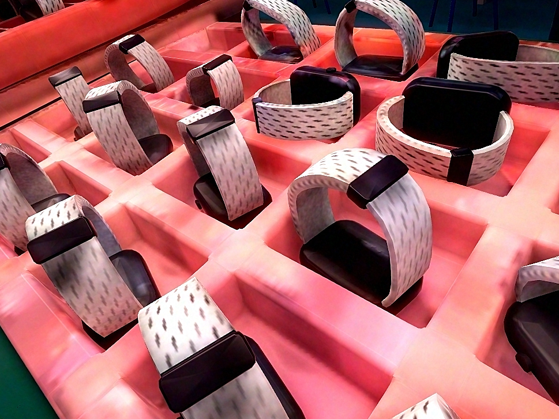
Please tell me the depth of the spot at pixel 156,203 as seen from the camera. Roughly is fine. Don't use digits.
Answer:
eight inches
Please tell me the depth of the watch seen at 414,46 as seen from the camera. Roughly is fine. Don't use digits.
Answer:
ten inches
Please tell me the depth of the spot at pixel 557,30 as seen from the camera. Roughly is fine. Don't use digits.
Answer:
twenty-three inches
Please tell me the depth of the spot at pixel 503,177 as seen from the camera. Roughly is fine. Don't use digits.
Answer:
eight inches
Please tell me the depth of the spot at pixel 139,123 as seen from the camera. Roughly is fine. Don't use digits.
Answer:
twelve inches
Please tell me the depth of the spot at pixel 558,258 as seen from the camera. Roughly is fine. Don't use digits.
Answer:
five inches
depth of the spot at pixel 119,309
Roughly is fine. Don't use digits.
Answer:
six inches
